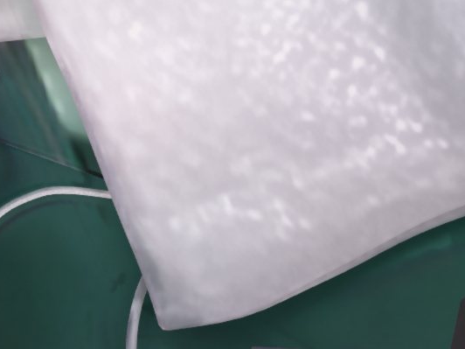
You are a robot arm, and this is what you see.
forward TCP travel left to the spot at pixel (x=339, y=67) ... 226 mm
side shift to align with the spot at pixel (x=337, y=183) ... 87 mm to the right
the spot at pixel (x=339, y=67) lateral offset from jaws ... 90 mm to the right
